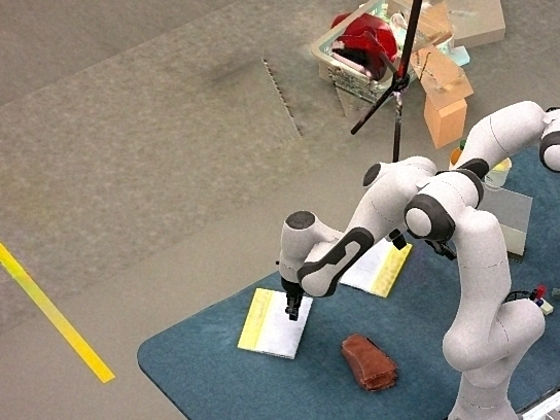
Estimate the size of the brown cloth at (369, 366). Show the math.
Actual size ~ 16.9 cm
Opposite edges: (342, 341), (390, 386)
Size in pixels = sqrt((390 - 342)**2 + (386 - 341)**2) = 66 px
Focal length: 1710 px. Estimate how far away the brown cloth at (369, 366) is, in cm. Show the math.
Depth = focal length * actual size / size in pixels = 1710 * 16.9 / 66 = 437.9 cm
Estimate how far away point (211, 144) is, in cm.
590.1
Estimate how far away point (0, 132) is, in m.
5.874
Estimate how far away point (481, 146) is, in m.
4.065
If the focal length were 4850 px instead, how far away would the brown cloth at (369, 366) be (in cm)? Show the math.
Depth = focal length * actual size / size in pixels = 4850 * 16.9 / 66 = 1241.9 cm
